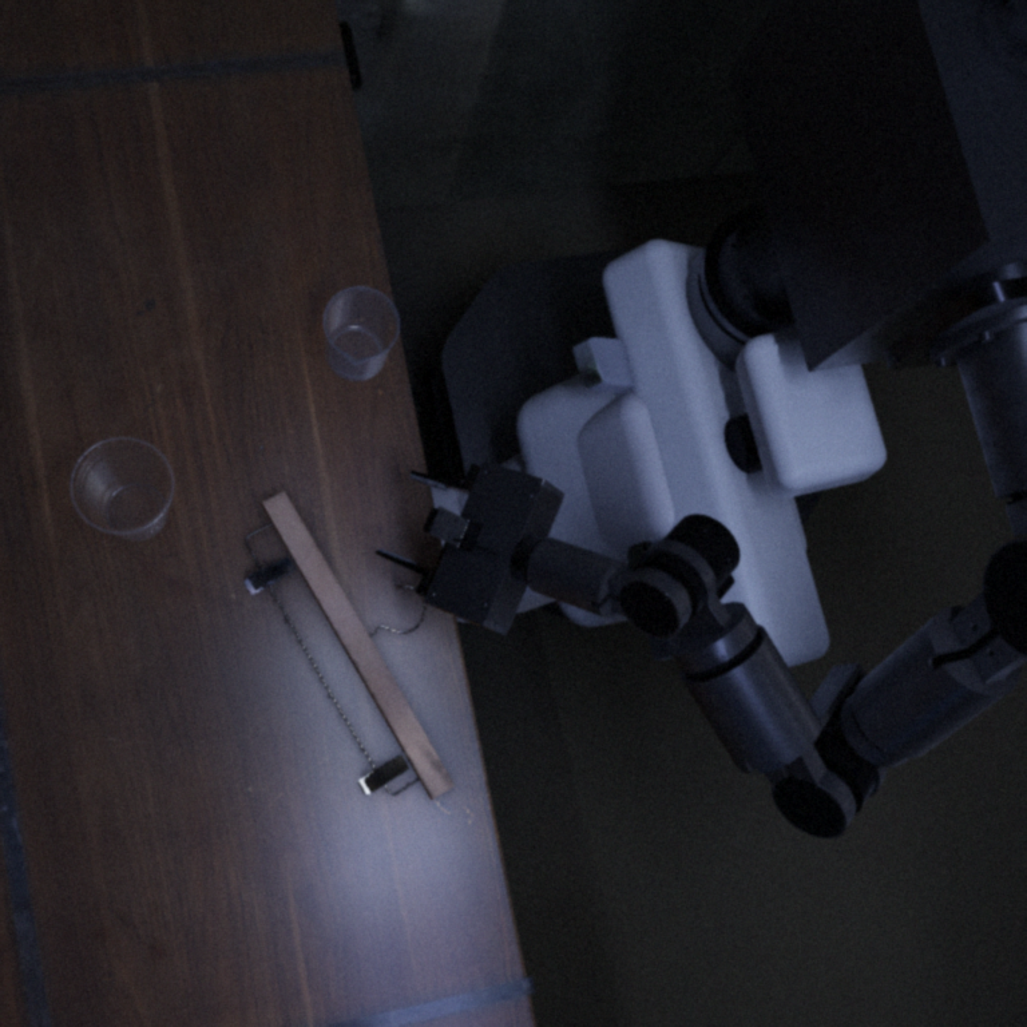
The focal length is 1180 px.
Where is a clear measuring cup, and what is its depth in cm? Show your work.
Location: (361, 351)
Endpoints: (325, 333), (398, 333)
Apparent size = 398 - 325 = 73 px
True size ~ 7.4 cm
Depth = focal length * true size / apparent size = 1180 * 7.4 / 73 = 119.6 cm
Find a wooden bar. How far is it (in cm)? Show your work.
Location: (421, 766)
Endpoints: (278, 493), (447, 790)
Apparent size = sqrt((447 - 278)**2 + (790 - 493)**2) = 342 px
True size ~ 35.5 cm
Depth = focal length * true size / apparent size = 1180 * 35.5 / 342 = 122.5 cm
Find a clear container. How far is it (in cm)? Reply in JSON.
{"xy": [112, 491], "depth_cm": 121.4}
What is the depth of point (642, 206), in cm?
238.9
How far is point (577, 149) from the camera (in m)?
2.180
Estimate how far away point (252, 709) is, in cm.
120.2
